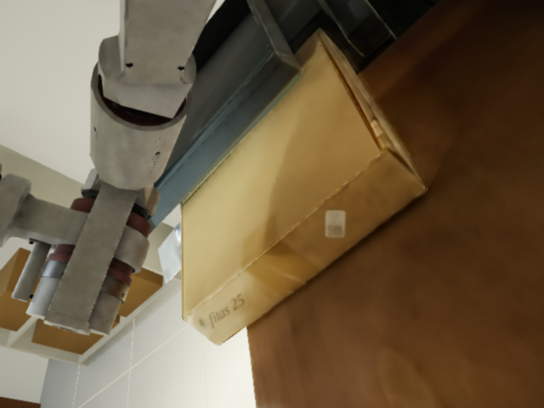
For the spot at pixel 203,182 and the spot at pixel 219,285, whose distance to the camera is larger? the spot at pixel 203,182
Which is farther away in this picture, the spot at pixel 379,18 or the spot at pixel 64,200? the spot at pixel 64,200
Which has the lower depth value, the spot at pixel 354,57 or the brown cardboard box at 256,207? the brown cardboard box at 256,207
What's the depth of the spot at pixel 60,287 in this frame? approx. 320 millimetres
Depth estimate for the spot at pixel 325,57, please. approx. 545 millimetres
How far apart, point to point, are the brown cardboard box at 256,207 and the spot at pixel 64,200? approx. 1609 millimetres
